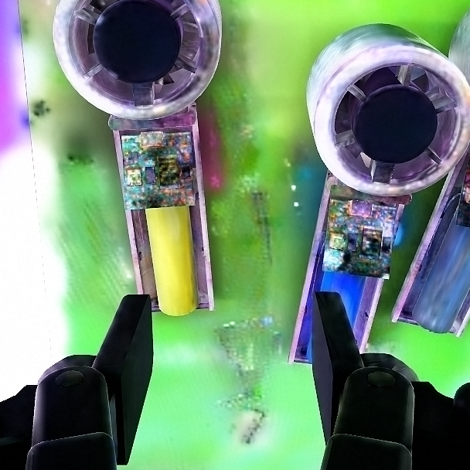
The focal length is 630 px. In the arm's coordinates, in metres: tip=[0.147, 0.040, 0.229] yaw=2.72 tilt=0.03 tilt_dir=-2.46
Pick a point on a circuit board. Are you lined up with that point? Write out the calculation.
Circuit board: at (158, 162)
Spot straight below the gripper: (235, 194)
Gap right in the image: about -0.031 m
Gap up in the image: about 0.023 m
Image right, in the arm's axes = (cos(yaw), sin(yaw)) = (cos(2.72), sin(2.72)) = (-0.912, 0.409)
Image up, in the arm's axes = (-sin(yaw), cos(yaw)) = (-0.409, -0.912)
Move = gap right * image right + gap up * image up = -0.031 * (-0.912, 0.409) + 0.023 * (-0.409, -0.912) = (0.019, -0.034) m
Target = tip + move = (0.147, 0.040) + (0.019, -0.034) = (0.166, 0.006) m
Length of the move = sqrt(0.019^2 + (-0.034)^2) = 0.039 m
Lined up (within 0.02 m)? 0.039 >= 0.02, so no
